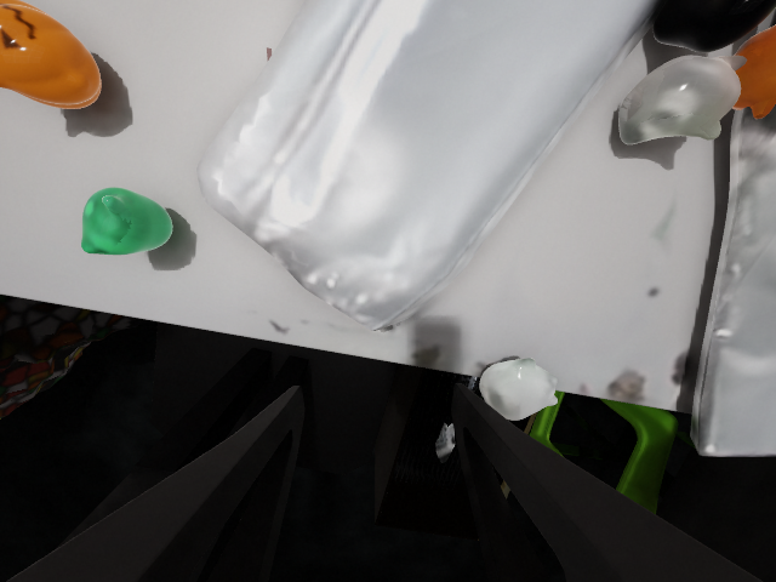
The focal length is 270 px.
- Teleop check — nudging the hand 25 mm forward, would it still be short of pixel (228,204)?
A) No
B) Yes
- B)
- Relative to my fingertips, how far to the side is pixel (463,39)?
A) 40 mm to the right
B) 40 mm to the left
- A)
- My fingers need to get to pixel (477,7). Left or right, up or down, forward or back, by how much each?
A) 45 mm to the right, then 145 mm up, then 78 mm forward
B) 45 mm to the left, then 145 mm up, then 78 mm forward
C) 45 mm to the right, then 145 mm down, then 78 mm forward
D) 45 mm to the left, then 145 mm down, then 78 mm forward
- A)
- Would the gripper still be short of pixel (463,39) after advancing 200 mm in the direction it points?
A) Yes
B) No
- B)
